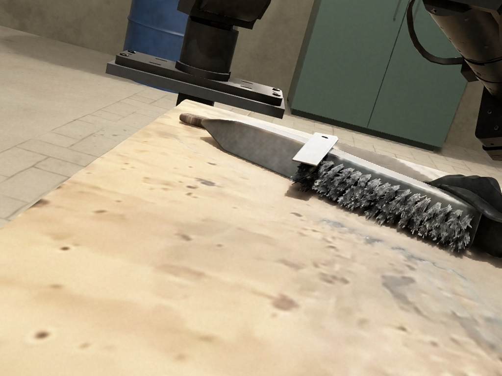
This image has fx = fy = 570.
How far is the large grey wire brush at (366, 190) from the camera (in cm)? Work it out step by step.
Actual size ≈ 20.7 cm
Endpoints: (205, 128), (475, 232)
Size in the image = √((475 - 205)² + (232 - 128)²) = 289 px
Distance from the camera = focal length × actual size / size in the image = 570 × 20.7 / 289 = 40.8 cm
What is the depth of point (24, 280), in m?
0.206
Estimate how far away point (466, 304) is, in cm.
28.5
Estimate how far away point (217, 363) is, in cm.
19.0
